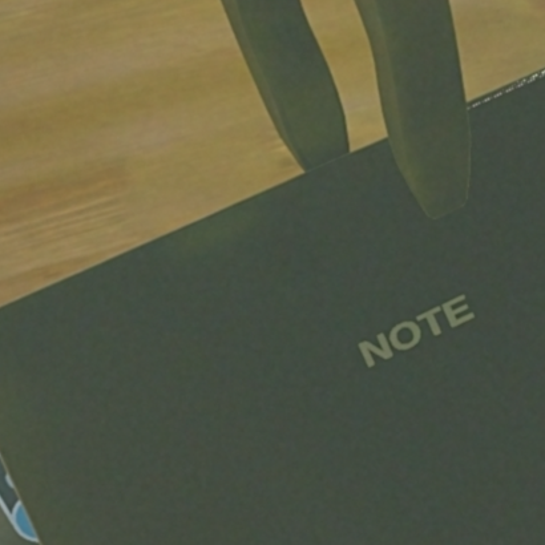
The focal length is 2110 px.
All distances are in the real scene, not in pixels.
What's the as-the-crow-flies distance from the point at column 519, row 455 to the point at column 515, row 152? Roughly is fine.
11 cm
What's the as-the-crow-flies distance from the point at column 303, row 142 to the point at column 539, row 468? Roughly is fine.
14 cm
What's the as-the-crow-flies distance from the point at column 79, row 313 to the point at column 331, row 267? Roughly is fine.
9 cm
